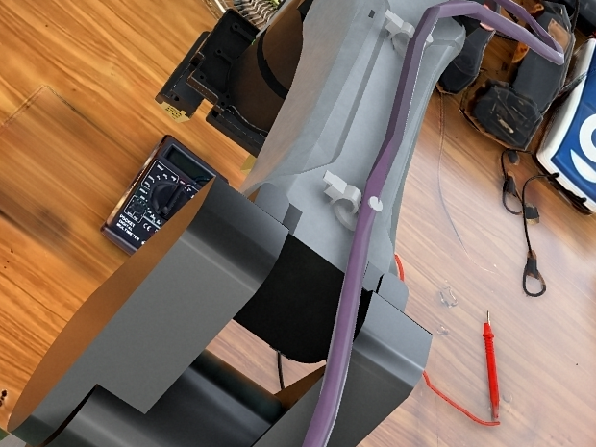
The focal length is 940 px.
(1) Identify whichever of the spot at pixel [192, 245] and the black cord at [533, 213] lies farther from the camera.
Solution: Of the spot at pixel [192, 245] and the black cord at [533, 213], the one sitting further away is the black cord at [533, 213].
(2) Identify whichever of the spot at pixel [143, 357] and the spot at pixel [440, 287] lies farther from the camera.
Solution: Of the spot at pixel [143, 357] and the spot at pixel [440, 287], the one sitting further away is the spot at pixel [440, 287].
(3) Identify whichever of the spot at pixel [582, 281] and the spot at pixel [80, 310] lies farther from the camera.
Solution: Of the spot at pixel [582, 281] and the spot at pixel [80, 310], the one sitting further away is the spot at pixel [582, 281].
(4) Identify whichever of the spot at pixel [376, 208] and the round wire mesh at [252, 4] lies farther from the camera.
Solution: Of the spot at pixel [376, 208] and the round wire mesh at [252, 4], the one sitting further away is the round wire mesh at [252, 4].
